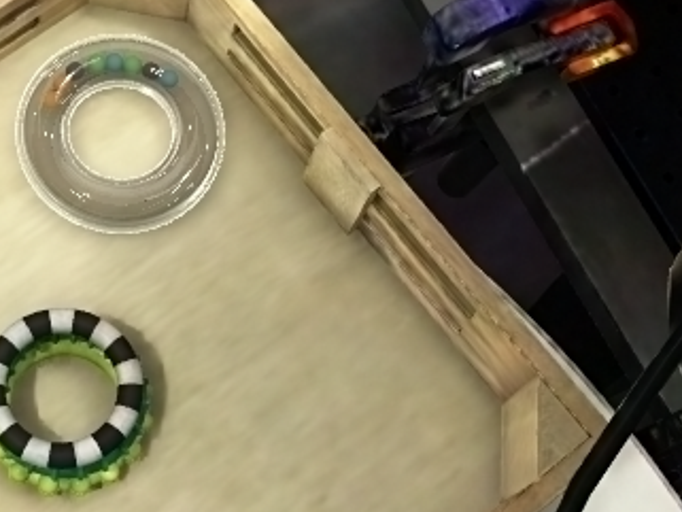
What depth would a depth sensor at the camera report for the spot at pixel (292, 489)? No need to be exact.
66 cm

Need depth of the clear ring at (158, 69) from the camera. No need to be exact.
68 cm

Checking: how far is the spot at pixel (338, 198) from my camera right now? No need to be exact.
67 cm

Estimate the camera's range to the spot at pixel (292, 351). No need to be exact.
67 cm

